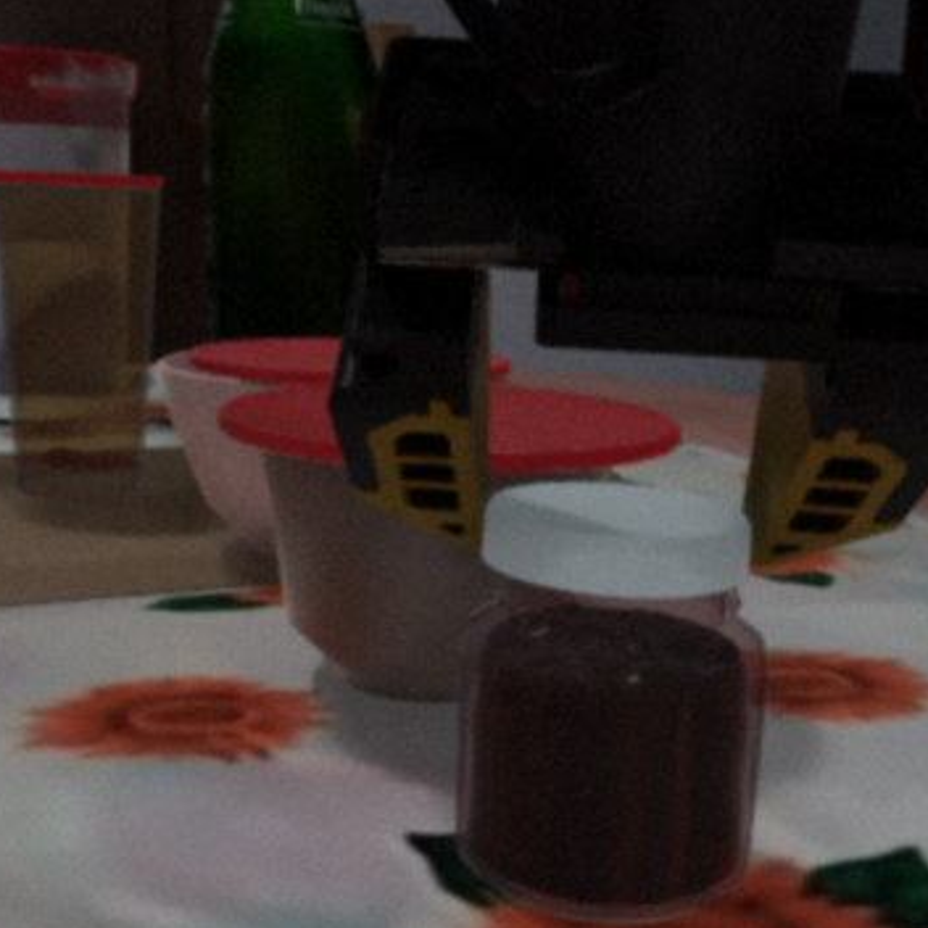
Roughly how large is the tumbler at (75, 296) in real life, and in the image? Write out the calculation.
True span ≈ 13.9 cm
Opposite edges: (75, 185), (75, 500)
Apparent span = 500 − 185 = 315 px
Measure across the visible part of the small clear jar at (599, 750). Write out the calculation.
True span ≈ 6.3 cm
Opposite edges: (456, 741), (758, 761)
Apparent span = √((758 − 456)² + (761 − 741)²) = 303 px
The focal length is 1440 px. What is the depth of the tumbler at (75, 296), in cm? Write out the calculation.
Distance from the camera = focal length × true span ÷ apparent span = 1440 × 13.9 ÷ 315 = 63.5 cm
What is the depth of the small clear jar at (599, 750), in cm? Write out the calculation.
Distance from the camera = focal length × true span ÷ apparent span = 1440 × 6.3 ÷ 303 = 29.9 cm
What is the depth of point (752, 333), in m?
0.232
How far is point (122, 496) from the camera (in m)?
0.664
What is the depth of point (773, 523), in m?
0.285
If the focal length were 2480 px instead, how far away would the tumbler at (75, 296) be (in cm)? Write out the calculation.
Distance from the camera = focal length × true span ÷ apparent span = 2480 × 13.9 ÷ 315 = 109.4 cm
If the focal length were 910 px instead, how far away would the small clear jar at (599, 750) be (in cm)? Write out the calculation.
Distance from the camera = focal length × true span ÷ apparent span = 910 × 6.3 ÷ 303 = 18.9 cm
